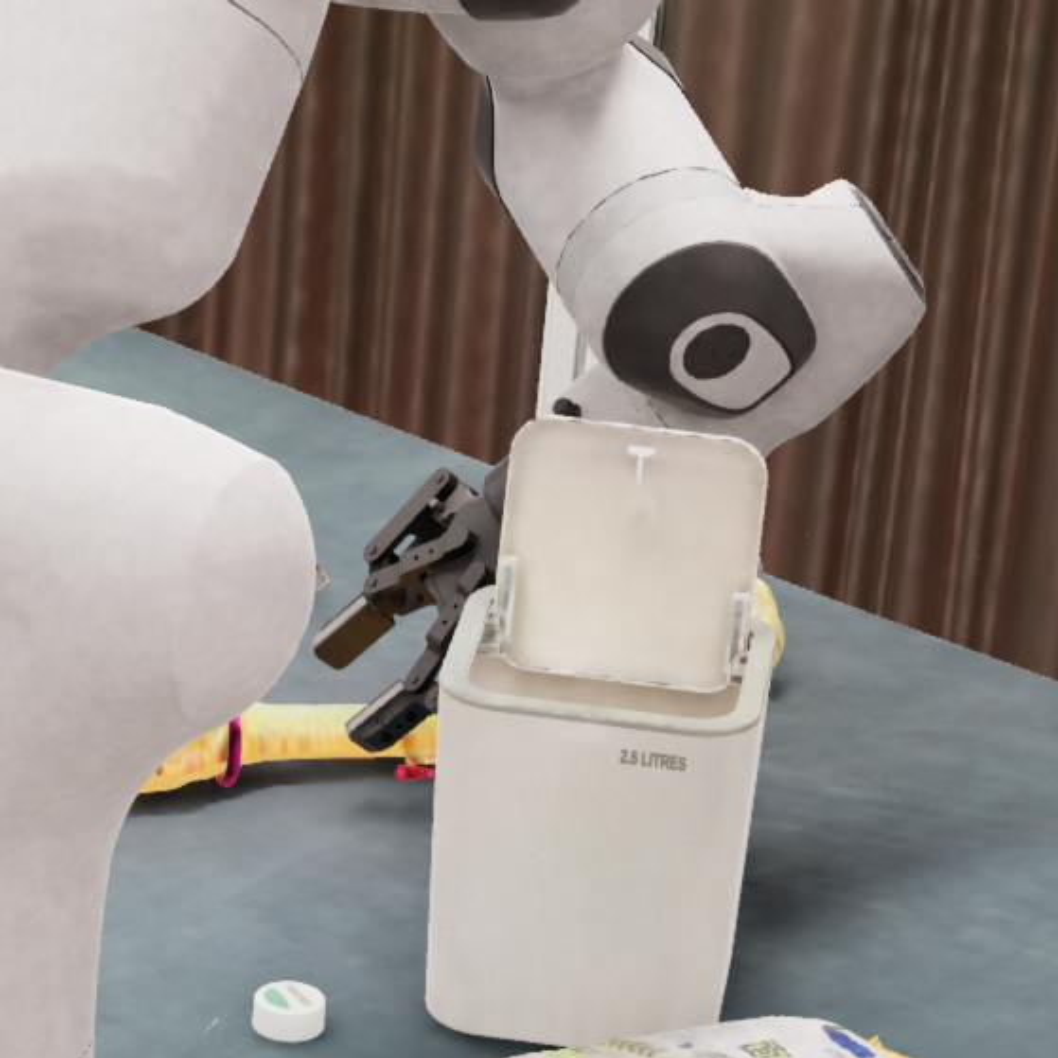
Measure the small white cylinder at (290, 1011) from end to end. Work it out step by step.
True size ≈ 3.1 cm
Edge pixels: (253, 1011), (325, 1011)
Size in pixels = 325 − 253 = 72 px
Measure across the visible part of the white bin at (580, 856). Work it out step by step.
True size ≈ 27.2 cm
Edge pixels: (557, 1044), (638, 426)
Size in pixels = √((638 − 557)² + (1044 − 426)²) = 623 px
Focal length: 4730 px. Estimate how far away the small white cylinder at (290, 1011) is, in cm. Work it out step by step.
Depth = focal length × true size / size in pixels = 4730 × 3.1 / 72 = 203.7 cm
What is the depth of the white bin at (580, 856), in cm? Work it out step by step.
Depth = focal length × true size / size in pixels = 4730 × 27.2 / 623 = 206.5 cm
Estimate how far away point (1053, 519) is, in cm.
262.2
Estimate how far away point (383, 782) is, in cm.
228.2
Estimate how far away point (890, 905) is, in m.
2.213
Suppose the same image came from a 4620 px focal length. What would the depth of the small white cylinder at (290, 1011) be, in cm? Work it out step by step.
Depth = focal length × true size / size in pixels = 4620 × 3.1 / 72 = 198.9 cm
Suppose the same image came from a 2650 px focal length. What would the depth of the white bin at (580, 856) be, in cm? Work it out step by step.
Depth = focal length × true size / size in pixels = 2650 × 27.2 / 623 = 115.7 cm
